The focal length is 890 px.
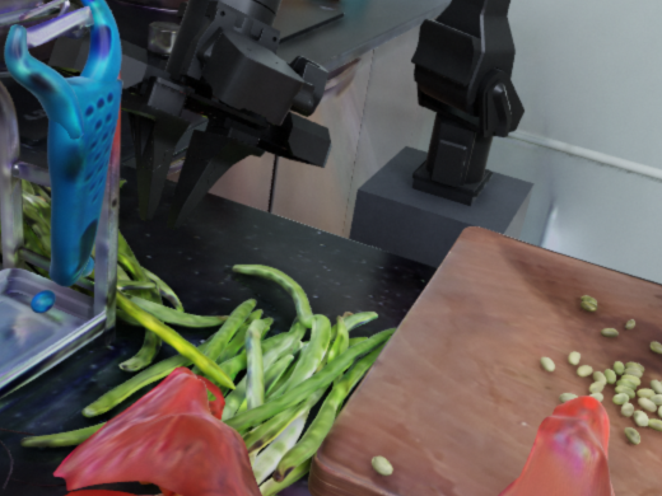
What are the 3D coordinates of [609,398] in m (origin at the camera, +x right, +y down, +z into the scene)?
(0.166, 0.090, 0.528)

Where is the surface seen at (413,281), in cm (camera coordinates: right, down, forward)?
(6.3, 2.6, 67.7)

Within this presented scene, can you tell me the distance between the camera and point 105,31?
40.2 centimetres

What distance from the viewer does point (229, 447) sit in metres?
0.376

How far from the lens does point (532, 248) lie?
26.73 inches

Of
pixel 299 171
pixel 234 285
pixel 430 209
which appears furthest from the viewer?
pixel 299 171

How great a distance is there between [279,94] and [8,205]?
0.575 ft

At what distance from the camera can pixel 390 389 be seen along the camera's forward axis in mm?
509

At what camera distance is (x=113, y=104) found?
0.411 metres

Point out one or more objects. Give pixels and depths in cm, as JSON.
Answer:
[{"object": "red plastic bag", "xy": [162, 435], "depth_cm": 36.4}, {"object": "blue peeler", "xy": [82, 97], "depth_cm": 38.9}, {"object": "long yellow-green pod", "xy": [203, 361], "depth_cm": 50.9}, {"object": "green bean pod", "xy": [103, 407], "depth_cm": 48.9}]

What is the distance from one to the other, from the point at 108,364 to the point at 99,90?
198 millimetres

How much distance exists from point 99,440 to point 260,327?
7.61 inches

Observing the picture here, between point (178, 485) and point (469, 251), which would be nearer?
point (178, 485)

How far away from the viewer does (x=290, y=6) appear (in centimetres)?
136.4

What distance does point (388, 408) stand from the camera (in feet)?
1.623

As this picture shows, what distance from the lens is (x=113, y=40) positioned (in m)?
0.405

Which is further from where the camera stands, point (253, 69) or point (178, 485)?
point (253, 69)

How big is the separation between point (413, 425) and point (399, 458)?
0.093ft
